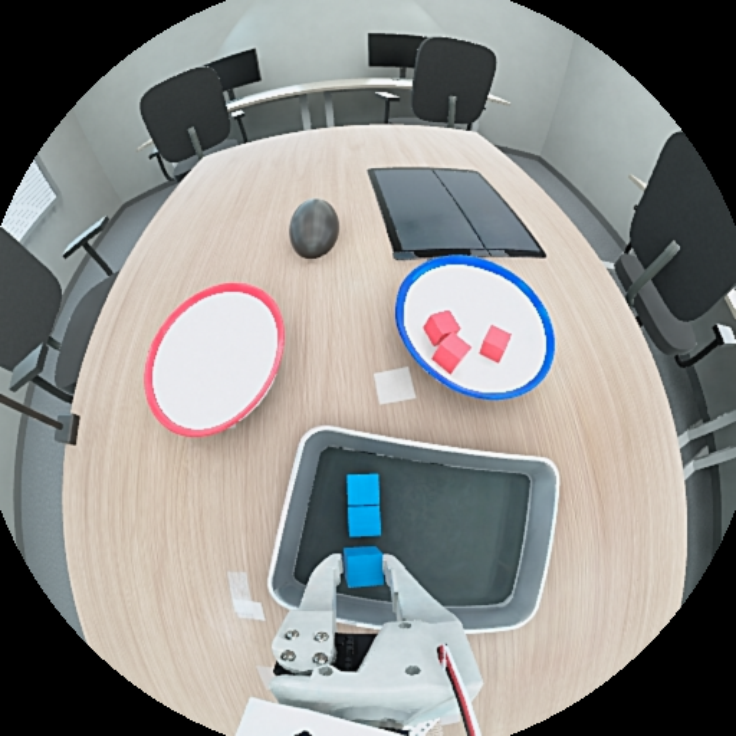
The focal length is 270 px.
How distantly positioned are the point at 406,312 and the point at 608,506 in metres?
0.270

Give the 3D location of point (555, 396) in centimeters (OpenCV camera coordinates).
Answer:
(17.5, 2.6, 21.0)

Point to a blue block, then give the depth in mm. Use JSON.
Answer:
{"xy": [365, 486], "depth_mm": 163}

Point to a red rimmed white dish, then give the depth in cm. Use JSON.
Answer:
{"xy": [187, 354], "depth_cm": 22.5}

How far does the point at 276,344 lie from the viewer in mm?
202

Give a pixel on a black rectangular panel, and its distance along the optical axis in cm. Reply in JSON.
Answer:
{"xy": [454, 216], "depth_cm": 31.1}

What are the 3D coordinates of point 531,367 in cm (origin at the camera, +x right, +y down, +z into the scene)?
(13.6, -0.1, 19.8)

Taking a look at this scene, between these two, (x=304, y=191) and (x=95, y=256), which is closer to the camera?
(x=304, y=191)

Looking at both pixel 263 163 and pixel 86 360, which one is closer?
pixel 86 360

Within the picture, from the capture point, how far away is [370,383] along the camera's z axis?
0.220m

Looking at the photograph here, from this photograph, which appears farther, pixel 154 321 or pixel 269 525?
pixel 154 321

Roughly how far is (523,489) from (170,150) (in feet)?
6.488

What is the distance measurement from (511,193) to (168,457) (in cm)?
60.7

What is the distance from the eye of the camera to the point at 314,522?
0.561 feet

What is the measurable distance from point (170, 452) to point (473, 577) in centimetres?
27.3

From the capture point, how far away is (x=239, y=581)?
15.0 centimetres

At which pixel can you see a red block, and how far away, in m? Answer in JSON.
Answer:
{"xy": [495, 335], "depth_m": 0.208}

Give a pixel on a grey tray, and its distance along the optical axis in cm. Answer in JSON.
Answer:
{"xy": [293, 503], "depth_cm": 16.2}

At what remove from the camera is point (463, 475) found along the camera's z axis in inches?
7.23

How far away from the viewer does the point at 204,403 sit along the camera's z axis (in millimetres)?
206

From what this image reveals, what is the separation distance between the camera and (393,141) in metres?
0.458

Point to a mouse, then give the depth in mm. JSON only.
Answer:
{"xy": [311, 217], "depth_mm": 265}

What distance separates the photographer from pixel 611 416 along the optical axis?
19.8 cm
